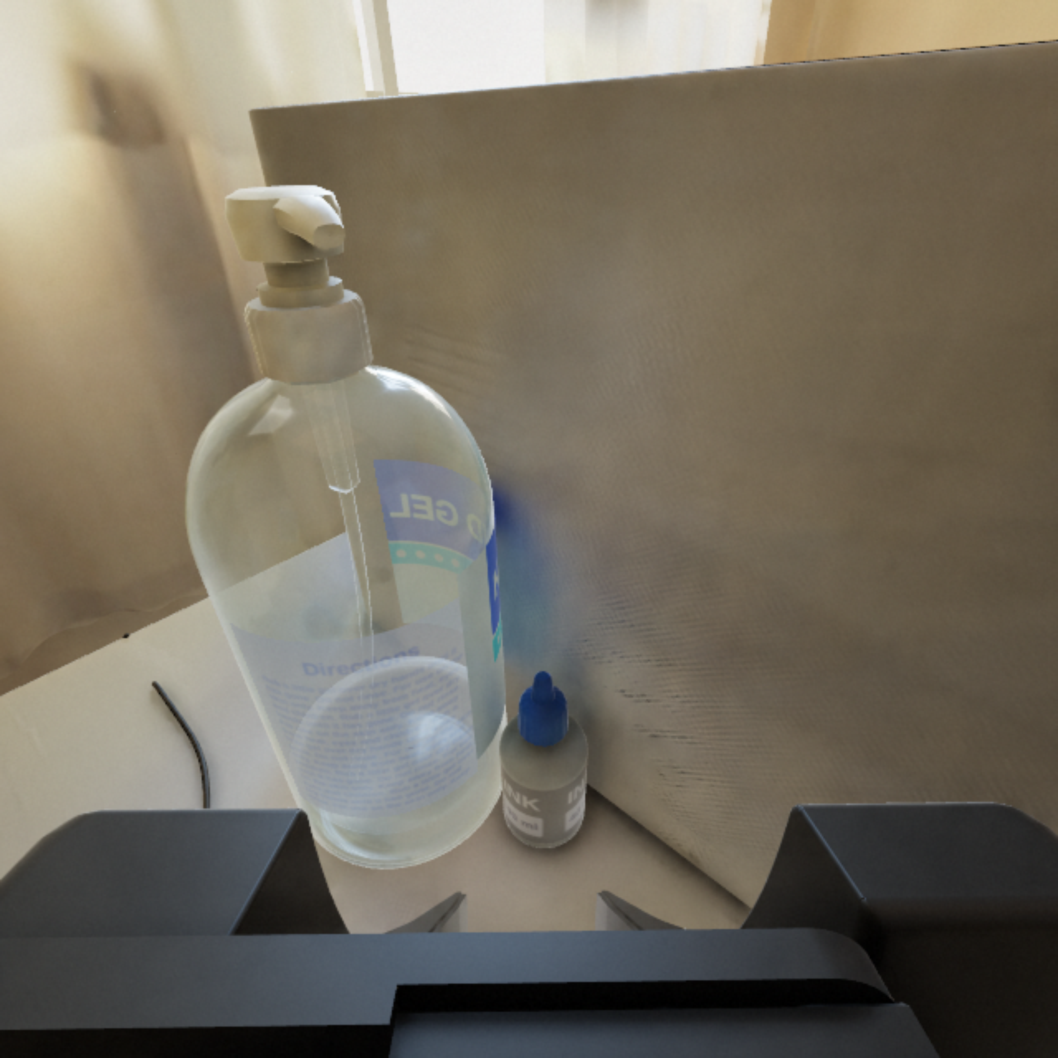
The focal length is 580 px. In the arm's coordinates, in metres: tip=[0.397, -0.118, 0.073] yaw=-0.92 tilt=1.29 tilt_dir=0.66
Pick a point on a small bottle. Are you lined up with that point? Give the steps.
Small bottle: pixel (554, 810)
Spot straight below the gripper: (536, 1049)
Error right in the image ≈ 0.009 m
Error up in the image ≈ 0.066 m
Image right, in the arm's axes = (cos(yaw), sin(yaw)) = (cos(-0.92), sin(-0.92)) = (0.606, -0.796)
Image up, in the arm's axes = (-sin(yaw), cos(yaw)) = (0.796, 0.606)
Move = error right · image right + error up · image up = 0.009 · (0.606, -0.796) + 0.066 · (0.796, 0.606) = (0.058, 0.033) m
Goal = tip + move = (0.397, -0.118) + (0.058, 0.033) = (0.455, -0.085) m
Length of the move = √(0.058² + 0.033²) = 0.067 m
Lined up (within 0.02 m)? 0.067 ≥ 0.02, so no
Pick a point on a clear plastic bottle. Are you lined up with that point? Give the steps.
Clear plastic bottle: pixel (343, 599)
Spot straight below the gripper: (536, 1049)
Error right in the image ≈ -0.050 m
Error up in the image ≈ 0.057 m
Image right, in the arm's axes = (cos(yaw), sin(yaw)) = (cos(-0.92), sin(-0.92)) = (0.606, -0.796)
Image up, in the arm's axes = (-sin(yaw), cos(yaw)) = (0.796, 0.606)
Move = error right · image right + error up · image up = -0.050 · (0.606, -0.796) + 0.057 · (0.796, 0.606) = (0.015, 0.074) m
Goal = tip + move = (0.397, -0.118) + (0.015, 0.074) = (0.412, -0.044) m
Length of the move = √(0.015² + 0.074²) = 0.076 m
Lined up (within 0.02 m)? 0.076 ≥ 0.02, so no
